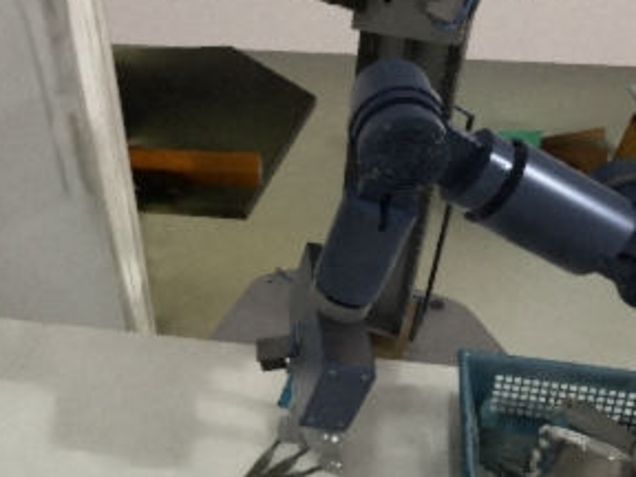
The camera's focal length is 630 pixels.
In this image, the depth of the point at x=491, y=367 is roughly 64.2 cm.
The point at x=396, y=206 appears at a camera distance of 47.5 cm.
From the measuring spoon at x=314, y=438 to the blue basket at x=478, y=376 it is 17.5 cm.
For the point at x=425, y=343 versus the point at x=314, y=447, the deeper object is the point at x=425, y=343.
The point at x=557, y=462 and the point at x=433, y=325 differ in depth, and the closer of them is the point at x=557, y=462.
